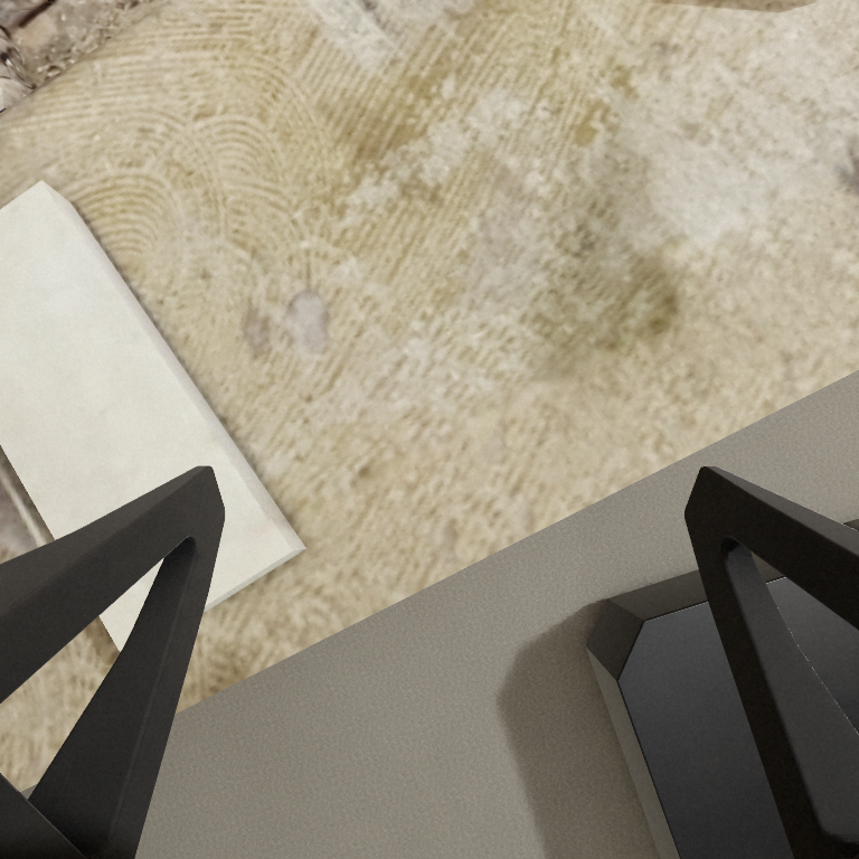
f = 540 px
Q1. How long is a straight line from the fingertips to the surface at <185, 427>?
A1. around 195 mm

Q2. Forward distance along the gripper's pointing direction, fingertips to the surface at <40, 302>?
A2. around 182 mm

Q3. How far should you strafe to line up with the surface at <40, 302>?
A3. 207 mm to the left

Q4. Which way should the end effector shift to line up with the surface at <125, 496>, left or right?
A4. left

